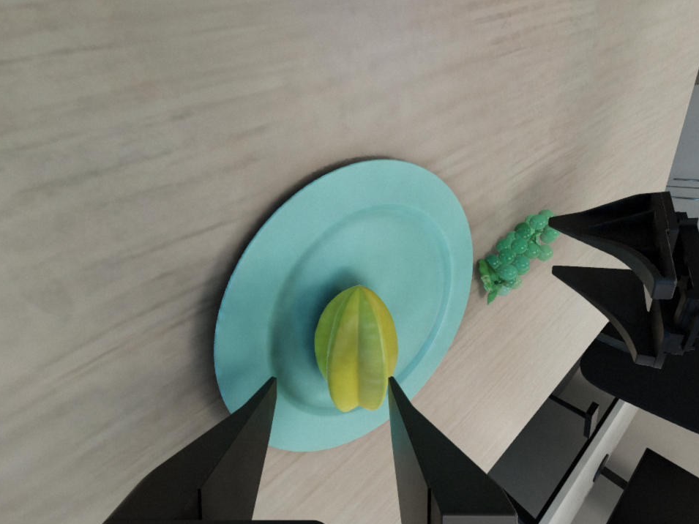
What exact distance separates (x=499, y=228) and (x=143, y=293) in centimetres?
33.4

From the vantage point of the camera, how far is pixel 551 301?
485 millimetres

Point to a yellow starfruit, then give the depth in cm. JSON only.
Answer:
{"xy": [356, 336], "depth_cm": 18.4}

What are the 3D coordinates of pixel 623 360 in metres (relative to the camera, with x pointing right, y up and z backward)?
(1.294, -0.464, -1.350)

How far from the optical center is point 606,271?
31.5cm

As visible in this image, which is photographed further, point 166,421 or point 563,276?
point 563,276

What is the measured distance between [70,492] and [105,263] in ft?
0.44

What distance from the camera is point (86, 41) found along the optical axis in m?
0.12

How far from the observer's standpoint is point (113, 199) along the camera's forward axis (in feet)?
0.45

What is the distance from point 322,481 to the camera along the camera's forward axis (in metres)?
0.28

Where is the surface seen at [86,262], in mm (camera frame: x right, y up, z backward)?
(-123, 0, -138)

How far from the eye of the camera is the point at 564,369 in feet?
2.14

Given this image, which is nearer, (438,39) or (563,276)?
(438,39)

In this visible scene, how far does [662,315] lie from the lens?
233mm

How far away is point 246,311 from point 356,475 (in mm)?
252

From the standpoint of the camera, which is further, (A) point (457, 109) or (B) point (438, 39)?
(A) point (457, 109)

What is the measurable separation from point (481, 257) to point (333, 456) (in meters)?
0.26

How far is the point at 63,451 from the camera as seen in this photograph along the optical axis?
0.16 meters
